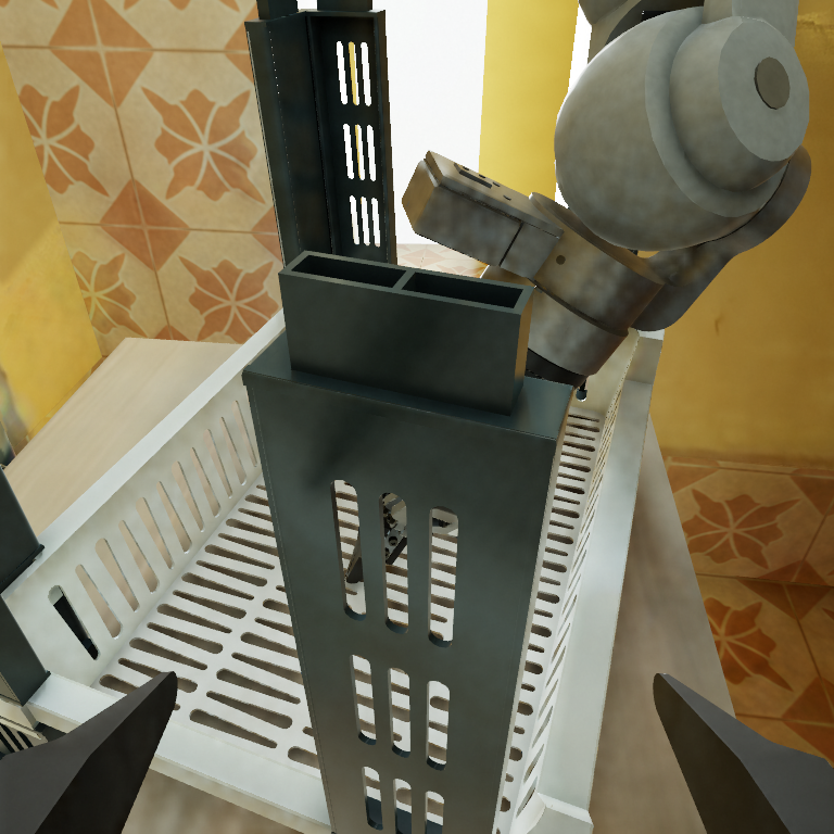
the white basket at (185, 738) forward separation from the fingertips along the tool axis ... 0.10 m
the white basket at (185, 738) alignment move from the gripper axis ... left: 0.09 m / down: 0.10 m
lateral and vertical TCP move to point (293, 703) ... left: 0.07 m / down: 0.15 m
L/R offset from the jaws to point (484, 243) ... right: 0.03 m
fingertip-to-point (0, 614) distance ... 0.19 m
remaining stroke from the jaw tips to point (293, 703) ... 0.20 m
